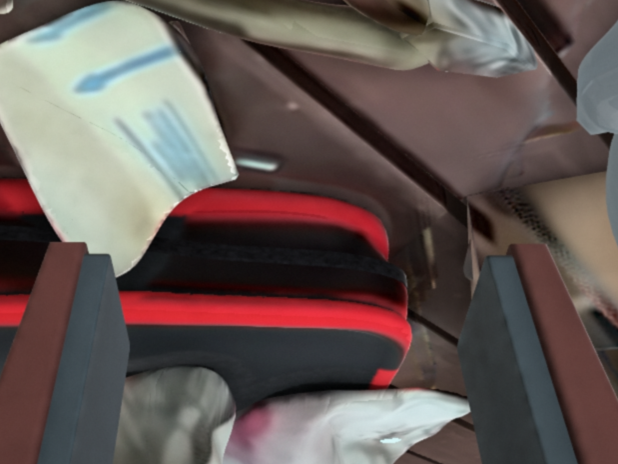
Query: Calculate the distance from pixel (535, 197) to the white curved sheet at (96, 120).
(a) 12 inches
(b) 7 inches
Result: b
Query: What depth would a depth sensor at the camera report for the white curved sheet at (96, 120)?
(a) 10 inches
(b) 36 inches
(c) 19 inches
(d) 66 inches
Result: a
Query: Give me the depth of pixel (235, 335).
(a) 12 inches
(b) 24 inches
Result: a
Query: If you measured straight from pixel (102, 262) to pixel (327, 302) with a ruler, what would you get?
(a) 8 inches
(b) 16 inches
(c) 4 inches
Result: a
Query: Along the viewing direction, how far away is pixel (536, 280)?
(a) 3 inches
(b) 6 inches
(c) 2 inches
Result: a
Query: Looking at this photo, is pixel (44, 432) farther from the camera than pixel (468, 352)?
(a) Yes
(b) No
Result: b
